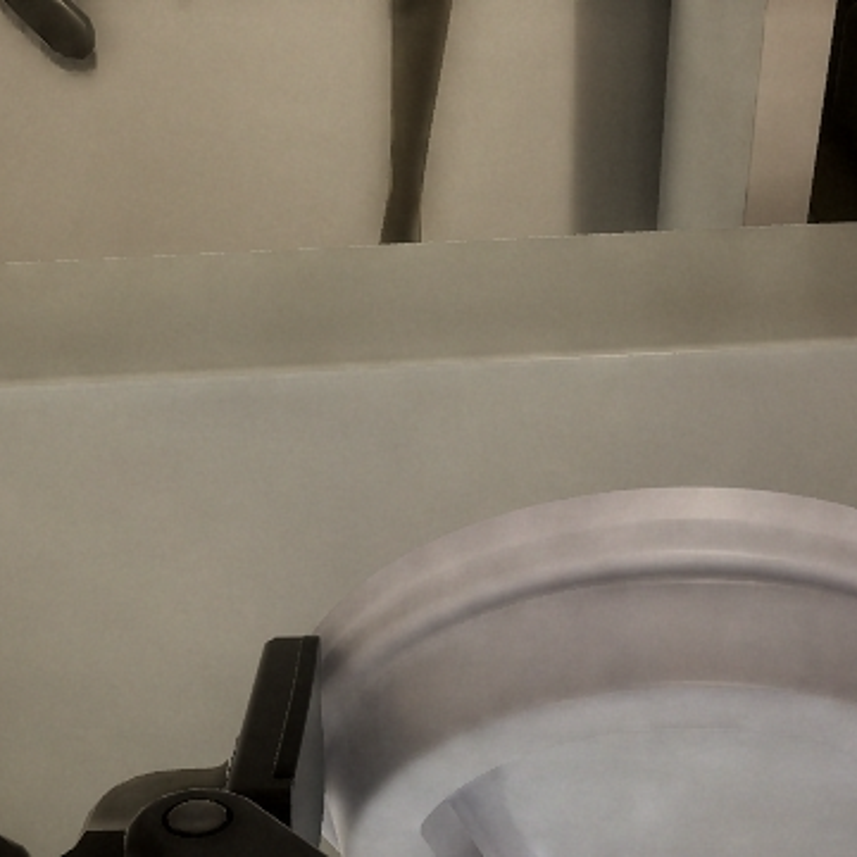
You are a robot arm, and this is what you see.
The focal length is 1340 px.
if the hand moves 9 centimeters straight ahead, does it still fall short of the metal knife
Yes.

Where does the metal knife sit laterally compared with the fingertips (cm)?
3.2 to the left

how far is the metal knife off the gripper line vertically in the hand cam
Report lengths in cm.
5.4 up

